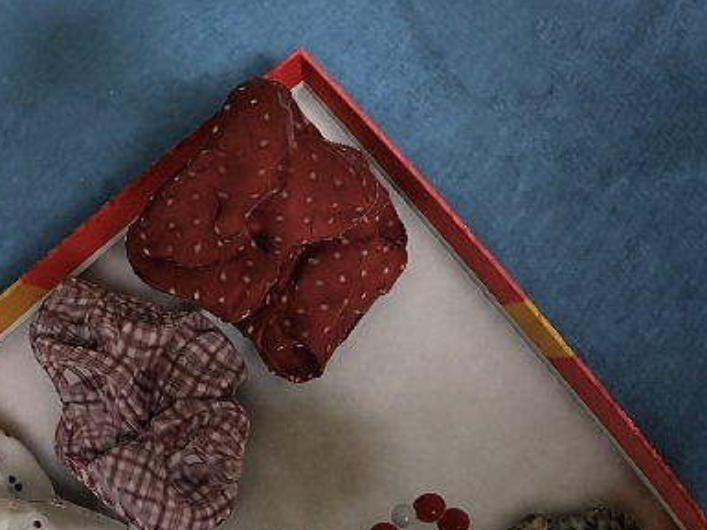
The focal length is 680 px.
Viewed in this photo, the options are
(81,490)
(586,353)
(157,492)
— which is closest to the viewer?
(157,492)

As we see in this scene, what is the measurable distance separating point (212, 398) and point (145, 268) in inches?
2.01

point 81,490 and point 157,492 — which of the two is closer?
point 157,492

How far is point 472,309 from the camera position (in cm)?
26.0

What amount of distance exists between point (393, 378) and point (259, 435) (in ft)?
0.18

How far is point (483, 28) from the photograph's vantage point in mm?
276

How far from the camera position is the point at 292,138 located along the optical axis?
0.670ft

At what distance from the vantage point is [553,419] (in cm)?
26.1

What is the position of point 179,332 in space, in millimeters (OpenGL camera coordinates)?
(-59, -24, -226)

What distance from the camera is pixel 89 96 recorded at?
0.854 feet

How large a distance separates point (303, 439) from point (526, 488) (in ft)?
0.30

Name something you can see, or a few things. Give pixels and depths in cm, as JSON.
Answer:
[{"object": "red polka dot scrunchie", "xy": [294, 250], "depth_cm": 23.0}, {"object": "red bead bracelet", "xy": [454, 523], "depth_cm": 16.8}, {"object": "plaid scrunchie", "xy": [114, 430], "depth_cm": 22.7}]

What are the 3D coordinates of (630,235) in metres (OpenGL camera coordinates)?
(0.119, 0.010, -0.274)

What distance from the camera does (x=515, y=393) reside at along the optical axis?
0.853 feet

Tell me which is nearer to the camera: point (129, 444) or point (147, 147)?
point (129, 444)

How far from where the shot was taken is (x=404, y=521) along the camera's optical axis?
0.17 meters

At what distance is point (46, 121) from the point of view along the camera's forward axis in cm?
25.7

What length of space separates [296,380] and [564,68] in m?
0.17
